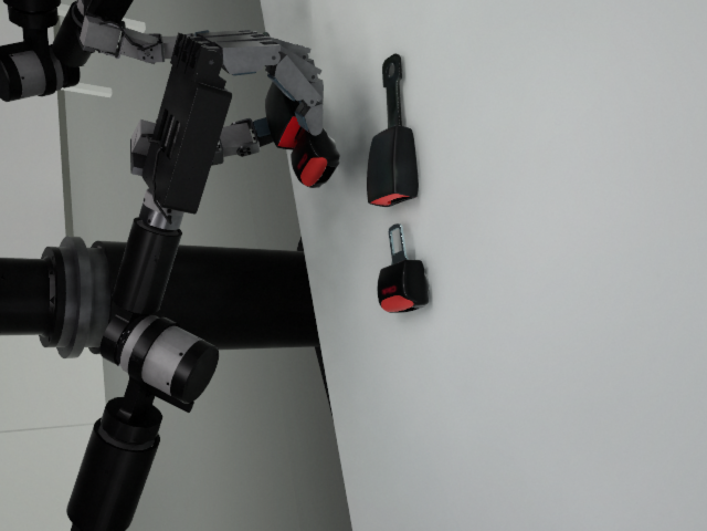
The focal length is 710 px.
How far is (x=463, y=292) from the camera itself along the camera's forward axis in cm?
66.5

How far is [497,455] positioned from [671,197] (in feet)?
0.86

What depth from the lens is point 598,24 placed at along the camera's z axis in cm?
55.4

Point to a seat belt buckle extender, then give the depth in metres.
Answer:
[408, 281], 0.690 metres

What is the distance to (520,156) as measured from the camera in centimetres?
61.3

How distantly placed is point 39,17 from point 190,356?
53.8 cm

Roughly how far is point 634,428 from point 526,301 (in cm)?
13.5

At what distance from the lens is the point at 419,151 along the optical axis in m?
0.72

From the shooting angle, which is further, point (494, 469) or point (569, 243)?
point (494, 469)

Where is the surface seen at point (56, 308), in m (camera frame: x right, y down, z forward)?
(-0.373, 0.053, 0.885)

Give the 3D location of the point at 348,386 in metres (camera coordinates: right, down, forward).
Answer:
(-0.006, 0.138, 0.812)

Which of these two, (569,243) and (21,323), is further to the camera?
(21,323)

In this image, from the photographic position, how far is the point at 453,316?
2.213 feet

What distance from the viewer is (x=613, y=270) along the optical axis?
53.6 centimetres

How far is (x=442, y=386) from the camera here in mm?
684

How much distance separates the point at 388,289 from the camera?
0.71m

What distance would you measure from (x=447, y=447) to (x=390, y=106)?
0.35 meters

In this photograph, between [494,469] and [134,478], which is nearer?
[494,469]

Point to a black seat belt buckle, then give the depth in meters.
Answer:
[399, 157], 0.710 meters
